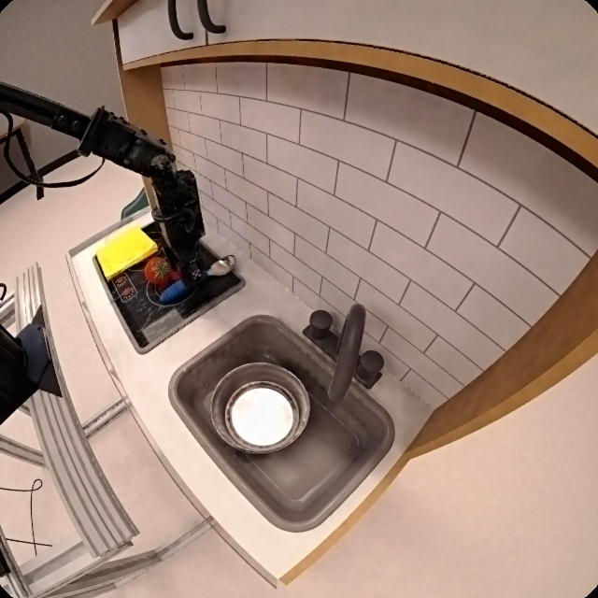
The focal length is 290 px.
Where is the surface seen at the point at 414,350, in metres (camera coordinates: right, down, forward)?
(0.124, 0.056, 0.286)

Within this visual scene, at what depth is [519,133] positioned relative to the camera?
11.0 cm

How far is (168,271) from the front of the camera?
0.405 meters

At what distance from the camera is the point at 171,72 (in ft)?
1.043

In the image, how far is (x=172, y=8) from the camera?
12.6 cm

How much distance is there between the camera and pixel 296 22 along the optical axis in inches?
4.10

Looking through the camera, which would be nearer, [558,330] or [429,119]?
[558,330]

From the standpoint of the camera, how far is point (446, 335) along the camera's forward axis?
24.1cm

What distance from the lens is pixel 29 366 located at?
0.245m

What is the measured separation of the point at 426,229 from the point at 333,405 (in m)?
0.258

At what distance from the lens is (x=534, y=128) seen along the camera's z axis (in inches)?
4.01

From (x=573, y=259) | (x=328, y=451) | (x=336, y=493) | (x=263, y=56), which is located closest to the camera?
(x=573, y=259)

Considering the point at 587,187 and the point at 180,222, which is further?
the point at 180,222

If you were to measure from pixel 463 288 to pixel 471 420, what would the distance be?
102mm

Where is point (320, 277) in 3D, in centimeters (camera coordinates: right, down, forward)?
(2.6, -2.6, 34.5)

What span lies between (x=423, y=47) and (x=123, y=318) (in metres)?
0.447

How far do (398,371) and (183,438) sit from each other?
0.265m
